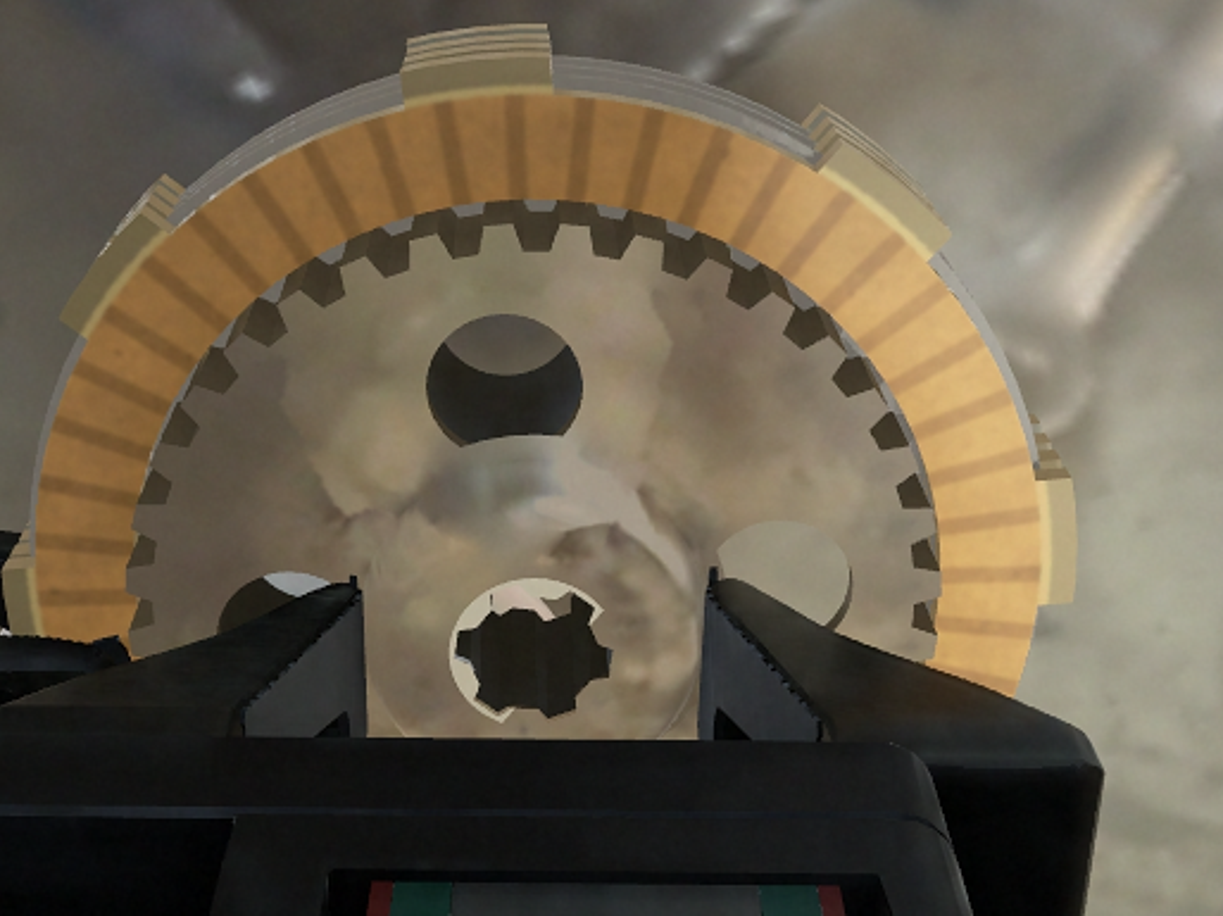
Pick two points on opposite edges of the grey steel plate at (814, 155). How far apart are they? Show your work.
Real span ≈ 2.8 cm
Edge pixels: (564, 73), (813, 147)
Span in the image = sqrt((813 - 564)^2 + (147 - 73)^2) = 260 px
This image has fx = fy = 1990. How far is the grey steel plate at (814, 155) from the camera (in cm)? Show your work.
Distance from the camera = focal length * real span / span in the image = 1990 * 2.8 / 260 = 21.4 cm
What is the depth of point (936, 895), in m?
0.121
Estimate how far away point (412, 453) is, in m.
0.213
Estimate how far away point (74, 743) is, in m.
0.137
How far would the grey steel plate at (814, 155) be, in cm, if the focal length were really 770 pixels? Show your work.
Distance from the camera = focal length * real span / span in the image = 770 * 2.8 / 260 = 8.3 cm
